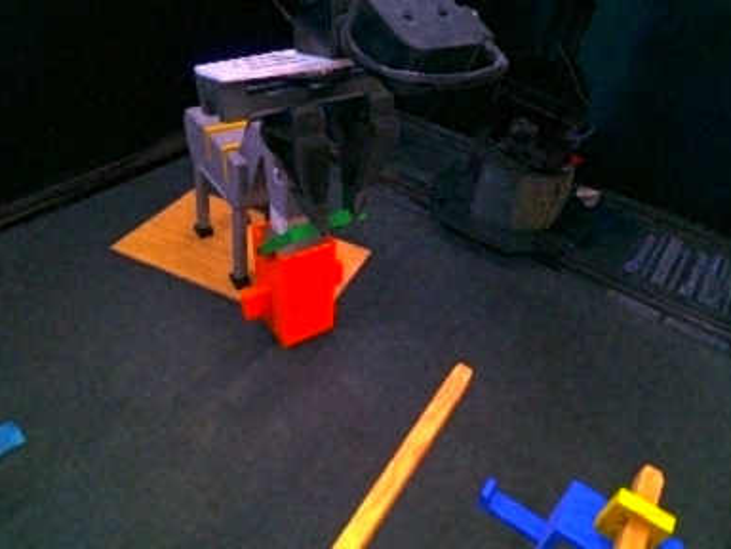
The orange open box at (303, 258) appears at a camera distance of 42.9 cm.
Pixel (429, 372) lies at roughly 48.3 cm from the camera.
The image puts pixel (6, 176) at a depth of 58.2 cm.
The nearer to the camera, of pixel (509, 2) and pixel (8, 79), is pixel (8, 79).
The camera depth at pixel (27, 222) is 59.9 cm.
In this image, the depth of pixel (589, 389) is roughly 48.2 cm.
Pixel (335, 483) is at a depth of 39.6 cm.
